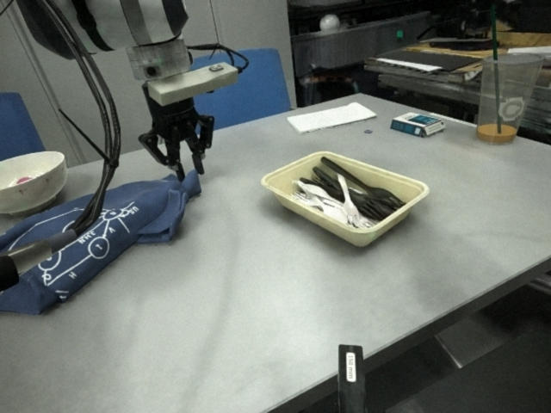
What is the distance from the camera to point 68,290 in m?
0.43

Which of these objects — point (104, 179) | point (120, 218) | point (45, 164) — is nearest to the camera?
point (104, 179)

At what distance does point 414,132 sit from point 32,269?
2.405ft

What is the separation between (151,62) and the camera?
489 millimetres

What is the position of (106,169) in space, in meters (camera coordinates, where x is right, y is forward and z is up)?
(-0.123, 0.245, 0.027)

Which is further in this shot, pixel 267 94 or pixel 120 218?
pixel 267 94

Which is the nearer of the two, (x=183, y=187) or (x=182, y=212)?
(x=182, y=212)

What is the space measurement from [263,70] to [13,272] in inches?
44.59

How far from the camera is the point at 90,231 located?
0.47 meters

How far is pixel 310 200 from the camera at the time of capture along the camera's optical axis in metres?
0.54

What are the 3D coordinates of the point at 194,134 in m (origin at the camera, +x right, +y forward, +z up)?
(-0.142, 0.588, 0.126)

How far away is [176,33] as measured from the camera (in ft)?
1.40

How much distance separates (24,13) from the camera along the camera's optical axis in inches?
14.10

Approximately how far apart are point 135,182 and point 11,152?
2.643 ft

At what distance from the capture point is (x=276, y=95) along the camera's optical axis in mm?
1182

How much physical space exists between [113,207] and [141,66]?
21.5 cm

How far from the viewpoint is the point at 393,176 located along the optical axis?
1.654ft
